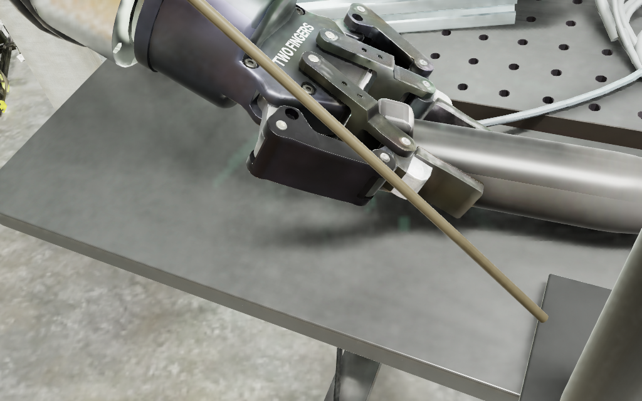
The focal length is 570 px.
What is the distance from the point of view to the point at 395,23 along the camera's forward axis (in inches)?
15.34

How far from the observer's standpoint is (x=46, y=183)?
380 mm

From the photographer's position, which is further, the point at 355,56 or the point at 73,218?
the point at 73,218

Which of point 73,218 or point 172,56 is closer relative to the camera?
point 172,56

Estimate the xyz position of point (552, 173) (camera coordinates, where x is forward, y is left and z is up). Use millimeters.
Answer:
(262, -107, 13)

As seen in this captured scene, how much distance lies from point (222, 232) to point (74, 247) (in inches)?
4.02

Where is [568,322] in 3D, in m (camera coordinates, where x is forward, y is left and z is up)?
(0.254, -0.111, -0.055)

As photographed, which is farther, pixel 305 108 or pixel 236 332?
pixel 236 332

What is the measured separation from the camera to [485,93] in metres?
0.347

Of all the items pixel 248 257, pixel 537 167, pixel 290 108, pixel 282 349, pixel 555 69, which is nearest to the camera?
pixel 290 108

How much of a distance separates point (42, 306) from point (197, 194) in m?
1.118

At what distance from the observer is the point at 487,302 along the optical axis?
27.7cm

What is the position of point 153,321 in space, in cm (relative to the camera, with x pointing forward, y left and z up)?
(122.4, 36.1, -26.1)

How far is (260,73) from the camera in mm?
253

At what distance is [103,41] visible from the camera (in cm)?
25.9

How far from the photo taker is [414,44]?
38.7 cm

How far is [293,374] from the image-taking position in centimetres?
110.5

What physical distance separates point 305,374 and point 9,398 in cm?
61.1

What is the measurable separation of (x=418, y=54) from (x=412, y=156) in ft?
0.260

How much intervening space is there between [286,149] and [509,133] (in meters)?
0.169

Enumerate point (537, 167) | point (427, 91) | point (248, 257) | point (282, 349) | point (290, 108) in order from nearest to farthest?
point (290, 108) → point (537, 167) → point (427, 91) → point (248, 257) → point (282, 349)

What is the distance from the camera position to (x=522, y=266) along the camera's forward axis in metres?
0.286

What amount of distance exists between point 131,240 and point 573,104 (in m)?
0.268
